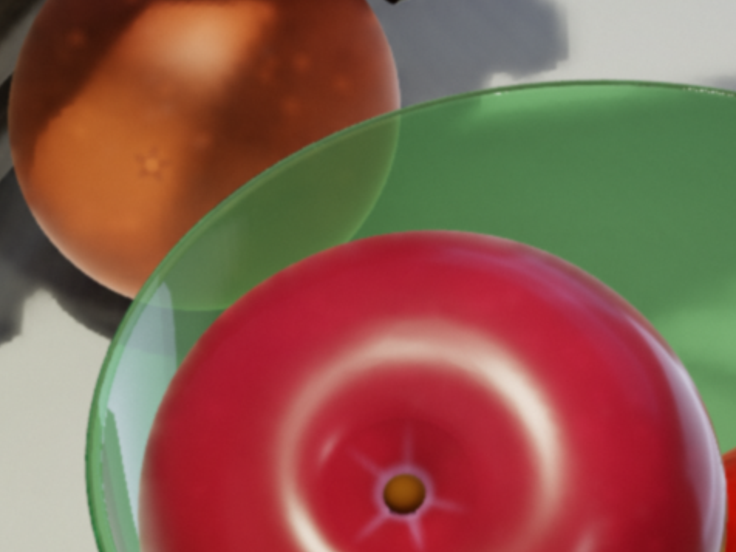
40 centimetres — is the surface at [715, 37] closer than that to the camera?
no
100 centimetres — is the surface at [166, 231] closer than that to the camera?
yes
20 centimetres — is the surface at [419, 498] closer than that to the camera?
no
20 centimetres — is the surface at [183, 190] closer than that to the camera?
no
